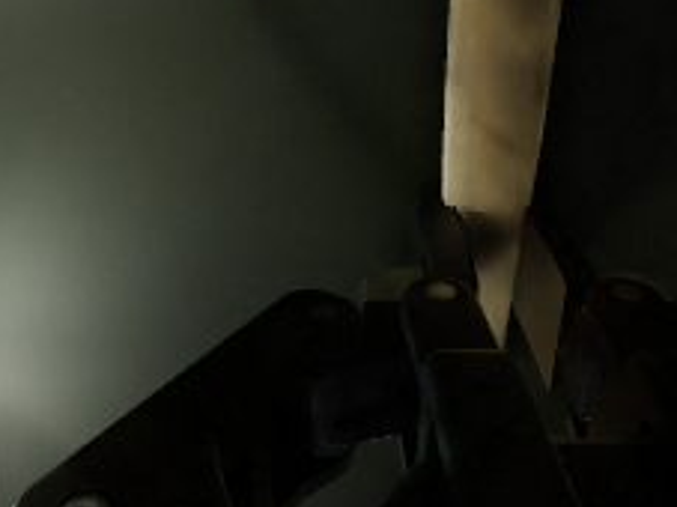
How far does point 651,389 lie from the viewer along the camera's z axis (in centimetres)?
10.4

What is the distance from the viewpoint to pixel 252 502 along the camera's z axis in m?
0.112

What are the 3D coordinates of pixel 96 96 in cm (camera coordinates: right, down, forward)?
(-4.7, -3.0, 15.9)

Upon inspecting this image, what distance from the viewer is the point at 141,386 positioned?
190 millimetres

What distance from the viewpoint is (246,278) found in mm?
179

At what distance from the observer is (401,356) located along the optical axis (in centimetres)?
12.4

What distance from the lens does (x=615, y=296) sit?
5.06 inches

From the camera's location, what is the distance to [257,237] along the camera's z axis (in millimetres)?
174

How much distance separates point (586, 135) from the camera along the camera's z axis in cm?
16.6

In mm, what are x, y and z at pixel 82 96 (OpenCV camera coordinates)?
(-50, -30, 159)

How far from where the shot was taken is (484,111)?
0.511ft
